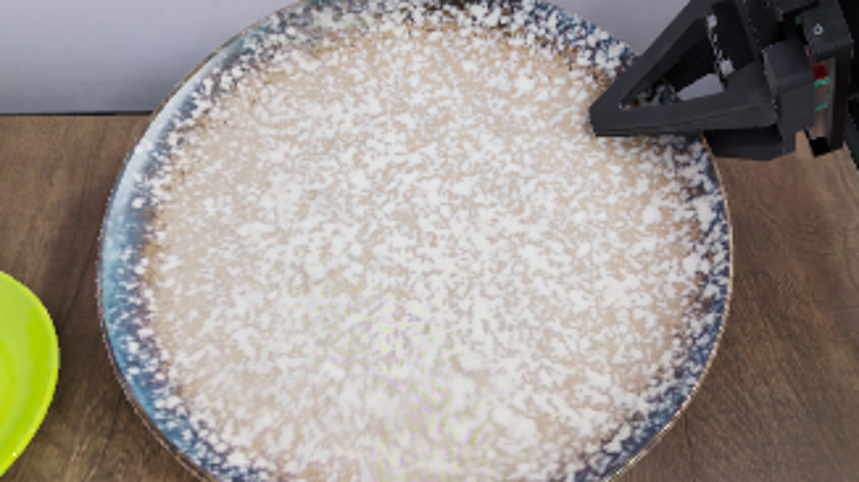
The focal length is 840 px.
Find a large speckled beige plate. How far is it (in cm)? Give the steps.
Position in the image: (346, 204)
Opposite edges: (98, 264), (731, 264)
Size in the image = 731 - 98 = 633 px
Physical size ≈ 27.2 cm
Depth = focal length × physical size / size in the image = 840 × 27.2 / 633 = 36.1 cm
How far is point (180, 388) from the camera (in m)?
0.352
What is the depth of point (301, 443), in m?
0.344
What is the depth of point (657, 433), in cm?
32.0
